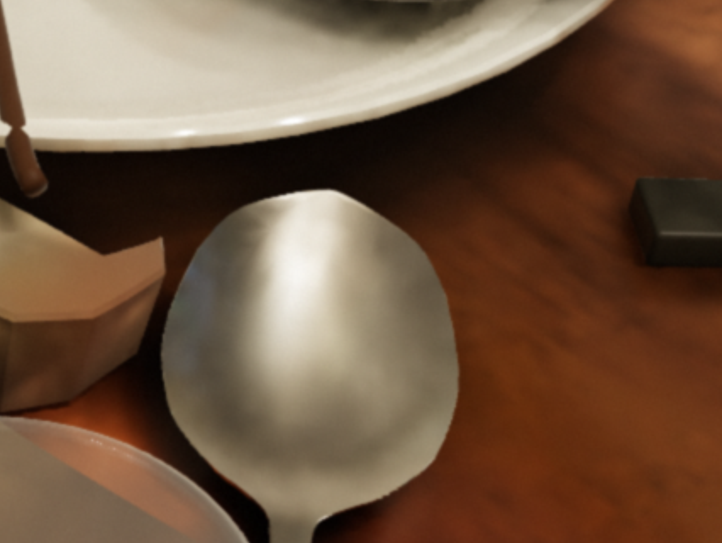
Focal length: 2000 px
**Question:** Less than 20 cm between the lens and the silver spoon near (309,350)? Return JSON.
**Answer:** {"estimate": false}

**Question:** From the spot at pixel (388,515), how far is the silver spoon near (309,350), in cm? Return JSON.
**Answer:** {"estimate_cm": 2.9}

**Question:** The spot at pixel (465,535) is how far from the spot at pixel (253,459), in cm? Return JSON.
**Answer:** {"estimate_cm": 3.0}

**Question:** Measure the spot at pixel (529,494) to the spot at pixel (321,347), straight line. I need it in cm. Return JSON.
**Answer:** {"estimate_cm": 3.6}

